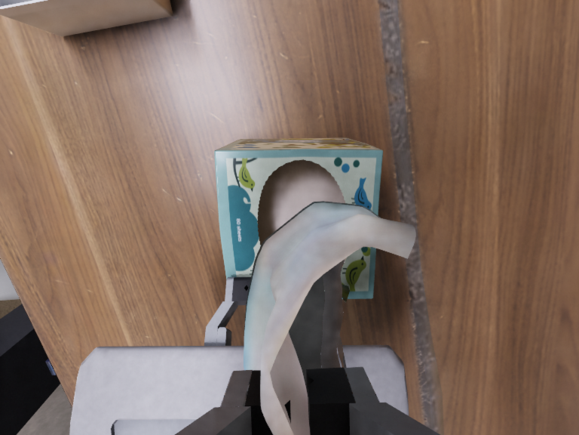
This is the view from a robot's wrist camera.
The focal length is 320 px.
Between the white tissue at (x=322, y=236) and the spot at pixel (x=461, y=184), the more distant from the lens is the spot at pixel (x=461, y=184).
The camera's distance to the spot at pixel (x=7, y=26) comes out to 30.6 cm.
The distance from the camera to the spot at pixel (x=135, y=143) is 33.8 cm.
